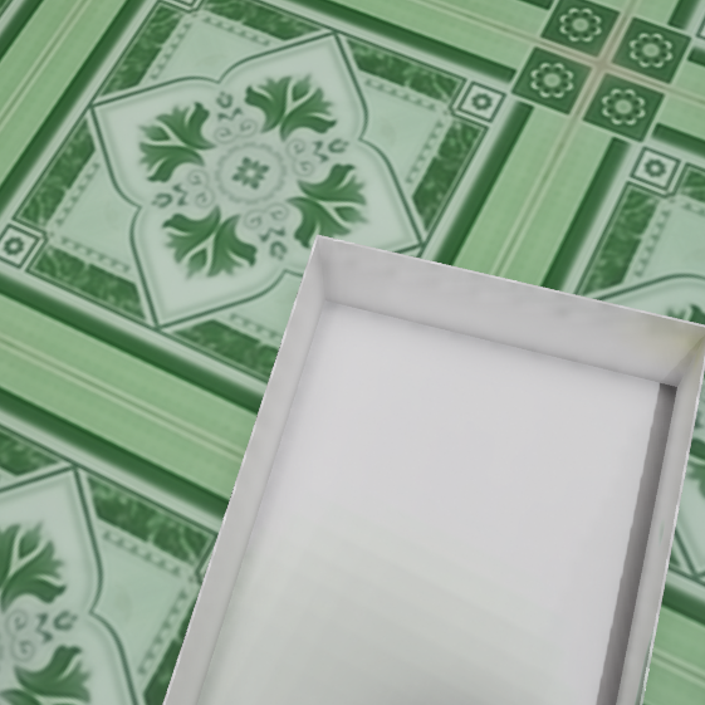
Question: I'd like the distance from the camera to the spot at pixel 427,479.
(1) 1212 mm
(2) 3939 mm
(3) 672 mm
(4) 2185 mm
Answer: 3

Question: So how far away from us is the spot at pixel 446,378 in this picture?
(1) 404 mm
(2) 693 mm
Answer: 2

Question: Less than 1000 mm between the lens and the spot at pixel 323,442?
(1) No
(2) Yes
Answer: 2

